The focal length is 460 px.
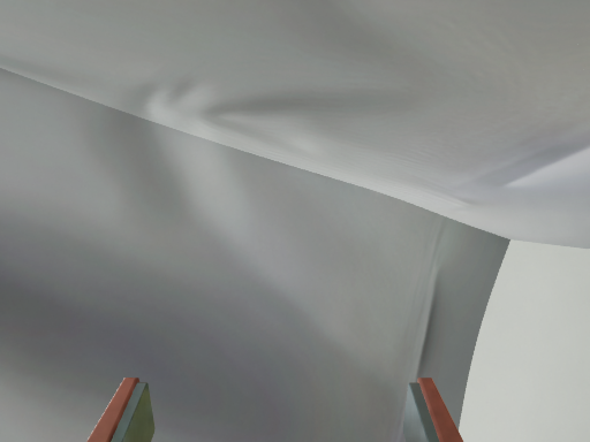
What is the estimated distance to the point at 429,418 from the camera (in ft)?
0.406

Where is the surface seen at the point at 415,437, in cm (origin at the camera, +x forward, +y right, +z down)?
(12.9, 3.4, 6.1)

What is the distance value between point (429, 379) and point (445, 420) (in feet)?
0.051

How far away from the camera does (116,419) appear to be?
0.122m

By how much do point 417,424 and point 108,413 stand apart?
8.4cm

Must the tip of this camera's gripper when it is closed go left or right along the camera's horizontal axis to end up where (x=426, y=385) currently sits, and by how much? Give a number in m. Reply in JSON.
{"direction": "right", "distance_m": 0.044}

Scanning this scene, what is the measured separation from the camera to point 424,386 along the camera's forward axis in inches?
5.27

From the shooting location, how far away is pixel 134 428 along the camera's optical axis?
0.411 ft

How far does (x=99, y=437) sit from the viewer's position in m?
0.117

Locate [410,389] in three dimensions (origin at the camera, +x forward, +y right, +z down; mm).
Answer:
(134, 34, 49)

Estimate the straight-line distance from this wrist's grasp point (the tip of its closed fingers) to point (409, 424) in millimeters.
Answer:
43

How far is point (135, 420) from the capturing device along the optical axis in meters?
0.126

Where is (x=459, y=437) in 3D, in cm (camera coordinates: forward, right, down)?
(11.7, 4.2, 5.5)

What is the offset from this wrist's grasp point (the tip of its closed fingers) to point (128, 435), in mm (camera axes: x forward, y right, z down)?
(-32, -39, 5)

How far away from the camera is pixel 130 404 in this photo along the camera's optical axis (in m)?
0.128

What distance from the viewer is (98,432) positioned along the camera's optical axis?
0.389 ft

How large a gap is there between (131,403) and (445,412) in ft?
0.284

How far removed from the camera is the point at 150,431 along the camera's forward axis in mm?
139
